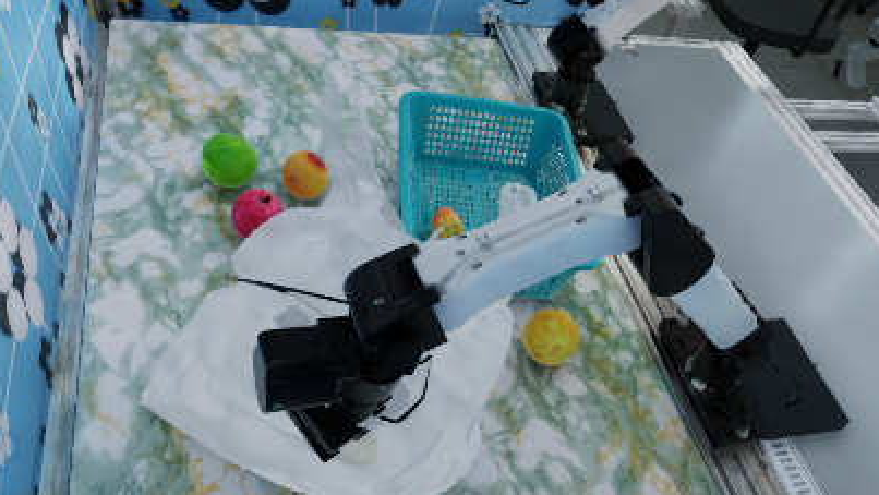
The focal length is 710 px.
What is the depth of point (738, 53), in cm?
162.7
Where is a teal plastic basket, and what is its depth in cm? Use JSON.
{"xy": [542, 142], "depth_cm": 113.2}
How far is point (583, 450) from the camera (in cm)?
85.1
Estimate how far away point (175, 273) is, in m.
0.895
